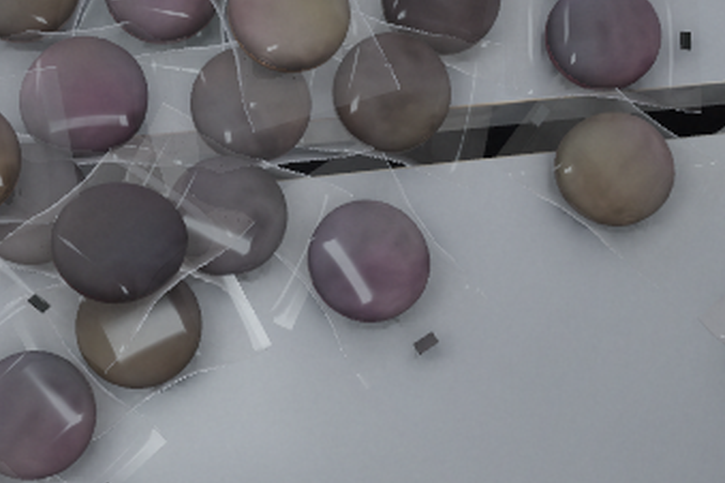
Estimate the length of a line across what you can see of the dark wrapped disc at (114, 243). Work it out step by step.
True span: about 4.8 cm
Edge pixels: (67, 196), (164, 293)
Span in the image = sqrt((164 - 67)^2 + (293 - 196)^2) = 137 px
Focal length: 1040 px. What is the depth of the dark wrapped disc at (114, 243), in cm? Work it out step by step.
Depth = focal length * true span / span in the image = 1040 * 4.8 / 137 = 36.4 cm
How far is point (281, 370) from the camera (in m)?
0.39
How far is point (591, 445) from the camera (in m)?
0.39
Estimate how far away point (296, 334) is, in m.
0.39
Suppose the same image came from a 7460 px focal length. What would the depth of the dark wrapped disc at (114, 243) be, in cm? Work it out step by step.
Depth = focal length * true span / span in the image = 7460 * 4.8 / 137 = 261.4 cm
